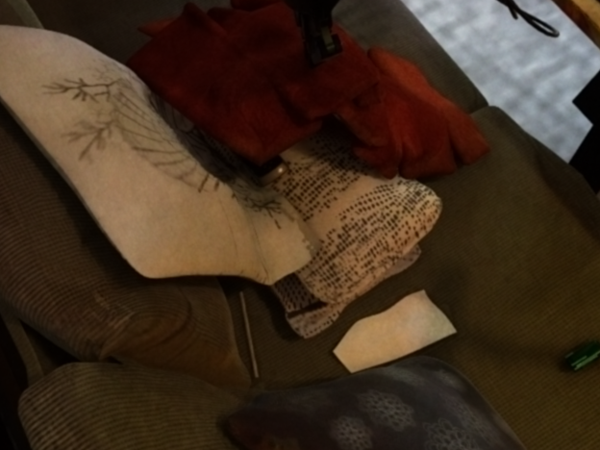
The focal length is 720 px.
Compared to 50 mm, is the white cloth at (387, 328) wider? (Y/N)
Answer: Y.
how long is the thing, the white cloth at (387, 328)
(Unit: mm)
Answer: Around 184 mm.
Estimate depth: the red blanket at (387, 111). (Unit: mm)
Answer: Around 1068 mm.
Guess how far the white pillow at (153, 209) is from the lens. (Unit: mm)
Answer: Around 805 mm.
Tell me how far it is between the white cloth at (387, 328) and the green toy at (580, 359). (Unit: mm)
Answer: Around 291 mm.
